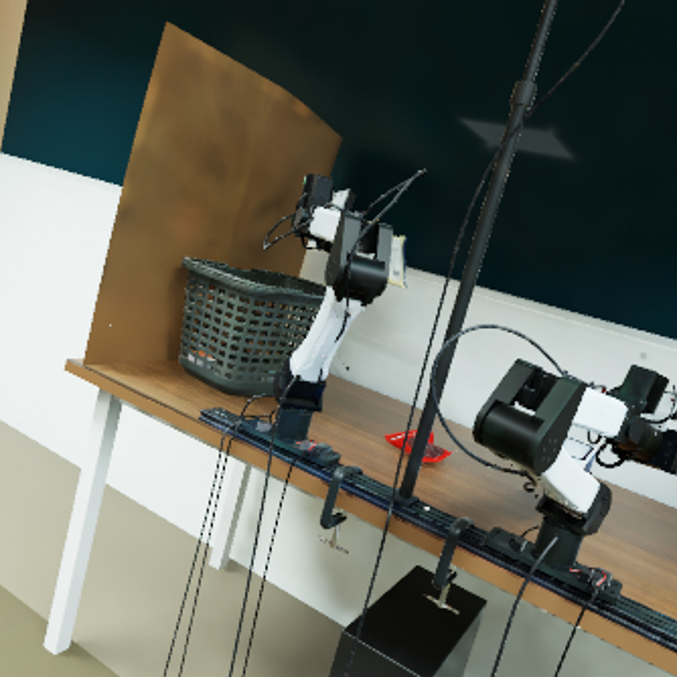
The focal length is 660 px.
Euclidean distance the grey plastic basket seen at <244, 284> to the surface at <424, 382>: 73 cm
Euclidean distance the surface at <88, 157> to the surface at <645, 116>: 204 cm
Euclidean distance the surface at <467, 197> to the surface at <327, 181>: 69 cm
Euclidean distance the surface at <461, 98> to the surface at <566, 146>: 34 cm
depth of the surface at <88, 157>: 266 cm
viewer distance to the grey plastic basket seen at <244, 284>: 143 cm
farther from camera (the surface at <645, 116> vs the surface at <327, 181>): the surface at <645, 116>
